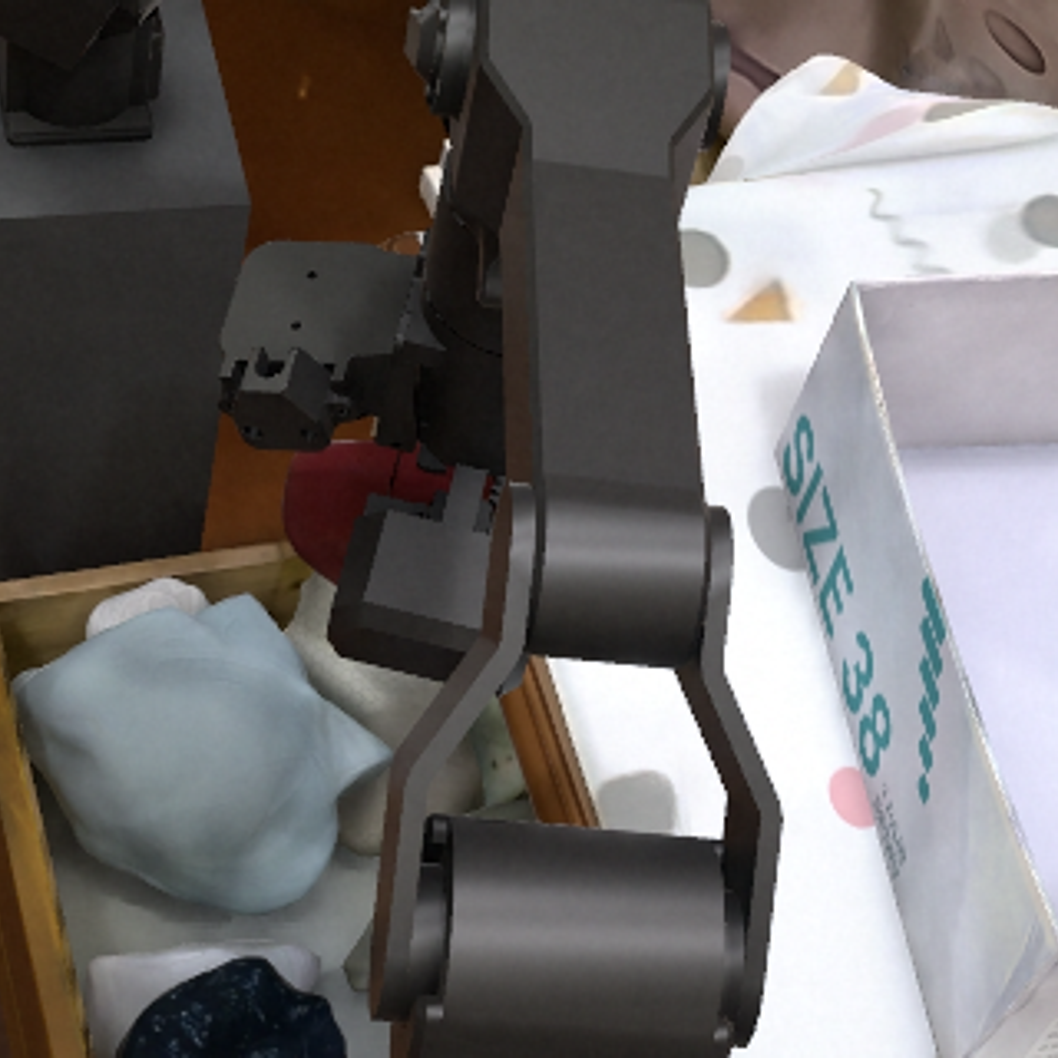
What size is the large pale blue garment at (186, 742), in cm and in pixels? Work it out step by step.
Real size ≈ 15.4 cm
Edge pixels: (93, 637), (313, 885)
Size in the image = √((313 − 93)² + (885 − 637)²) = 332 px
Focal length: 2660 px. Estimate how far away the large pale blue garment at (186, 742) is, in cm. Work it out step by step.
Depth = focal length × real size ÷ size in the image = 2660 × 15.4 ÷ 332 = 123.4 cm
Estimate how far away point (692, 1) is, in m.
0.696
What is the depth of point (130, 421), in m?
1.291
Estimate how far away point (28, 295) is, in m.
1.193
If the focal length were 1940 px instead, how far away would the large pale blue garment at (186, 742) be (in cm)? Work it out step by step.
Depth = focal length × real size ÷ size in the image = 1940 × 15.4 ÷ 332 = 90.0 cm
